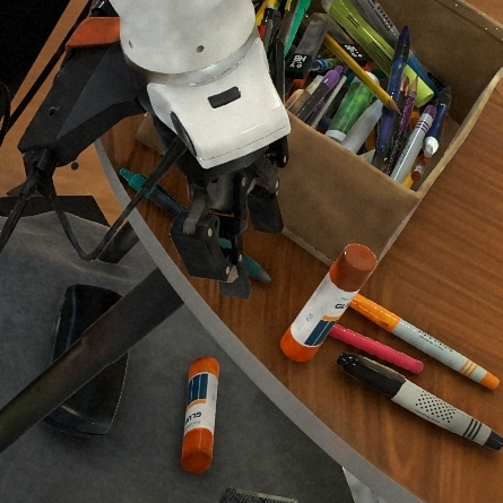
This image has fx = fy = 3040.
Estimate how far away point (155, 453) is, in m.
2.667
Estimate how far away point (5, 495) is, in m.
2.562
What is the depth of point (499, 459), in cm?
219.9
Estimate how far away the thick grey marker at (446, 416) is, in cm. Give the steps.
Actual size ≈ 8.6 cm
Edge pixels: (399, 390), (501, 448)
Size in pixels = √((501 − 399)² + (448 − 390)²) = 117 px
Depth = focal length × actual size / size in pixels = 3040 × 8.6 / 117 = 223.5 cm
